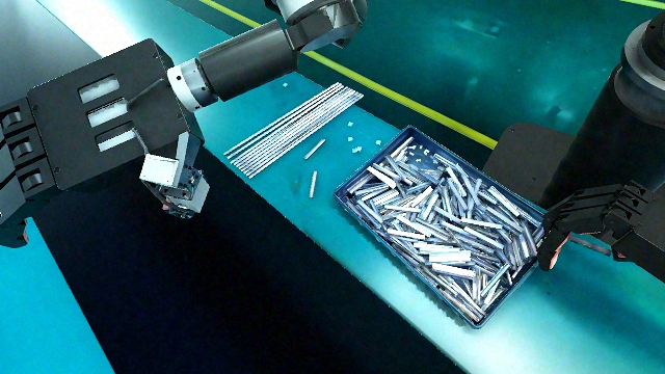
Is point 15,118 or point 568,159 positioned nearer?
point 15,118

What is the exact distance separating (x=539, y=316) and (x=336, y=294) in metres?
0.391

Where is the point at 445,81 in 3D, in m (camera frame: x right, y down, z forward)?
(0.604, -0.565, 1.922)

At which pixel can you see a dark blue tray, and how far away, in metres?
(419, 152), 0.897 metres

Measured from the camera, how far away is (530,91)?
1769 mm

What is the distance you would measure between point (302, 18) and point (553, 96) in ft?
5.856

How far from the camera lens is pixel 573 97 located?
170.2cm

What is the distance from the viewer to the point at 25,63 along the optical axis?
5.171 ft

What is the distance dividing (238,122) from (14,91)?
1.111 metres

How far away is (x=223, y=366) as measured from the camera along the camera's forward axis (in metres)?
0.747

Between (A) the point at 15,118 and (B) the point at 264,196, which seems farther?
(B) the point at 264,196

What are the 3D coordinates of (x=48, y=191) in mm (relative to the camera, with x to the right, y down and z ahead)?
(-264, 4, 334)

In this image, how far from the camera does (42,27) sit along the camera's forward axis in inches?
67.65

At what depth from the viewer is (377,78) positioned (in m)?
2.043

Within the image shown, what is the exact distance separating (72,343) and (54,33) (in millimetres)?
1506

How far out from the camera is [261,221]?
0.904 meters

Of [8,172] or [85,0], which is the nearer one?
[8,172]

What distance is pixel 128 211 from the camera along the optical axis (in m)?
1.018
